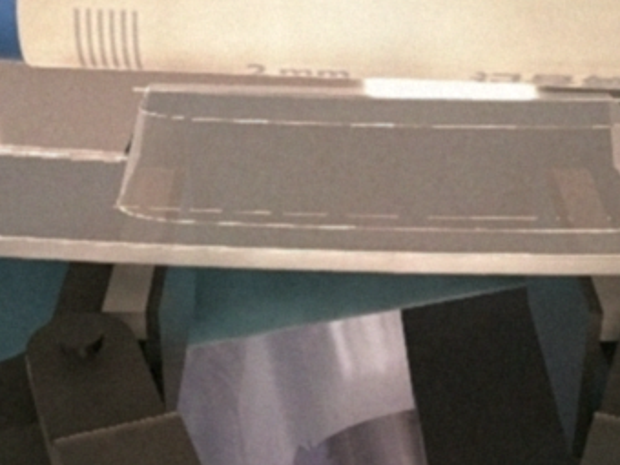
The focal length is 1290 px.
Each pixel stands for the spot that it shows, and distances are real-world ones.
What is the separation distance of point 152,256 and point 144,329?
0.013m

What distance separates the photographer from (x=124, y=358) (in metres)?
0.141

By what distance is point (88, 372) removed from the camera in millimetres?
139

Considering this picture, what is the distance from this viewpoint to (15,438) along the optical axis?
0.140 m

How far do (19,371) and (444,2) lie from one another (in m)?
0.070

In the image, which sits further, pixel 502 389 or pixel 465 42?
pixel 502 389

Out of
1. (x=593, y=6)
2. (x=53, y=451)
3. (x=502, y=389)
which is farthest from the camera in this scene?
(x=502, y=389)

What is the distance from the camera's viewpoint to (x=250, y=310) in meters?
0.204

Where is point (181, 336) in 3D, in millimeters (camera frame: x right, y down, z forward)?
(-17, 14, 173)

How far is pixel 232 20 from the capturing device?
0.165 metres

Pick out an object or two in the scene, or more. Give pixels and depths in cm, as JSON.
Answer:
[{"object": "white marker", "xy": [394, 13], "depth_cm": 16.5}]

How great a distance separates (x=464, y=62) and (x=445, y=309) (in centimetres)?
35.0

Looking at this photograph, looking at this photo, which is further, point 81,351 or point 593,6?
point 593,6

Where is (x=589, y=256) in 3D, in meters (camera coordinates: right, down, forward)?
(0.031, 0.003, 0.141)

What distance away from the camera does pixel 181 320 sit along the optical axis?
0.568 ft

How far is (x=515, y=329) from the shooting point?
48.1cm

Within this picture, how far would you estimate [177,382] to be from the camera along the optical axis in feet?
0.556

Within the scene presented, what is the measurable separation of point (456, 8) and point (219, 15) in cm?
3.1
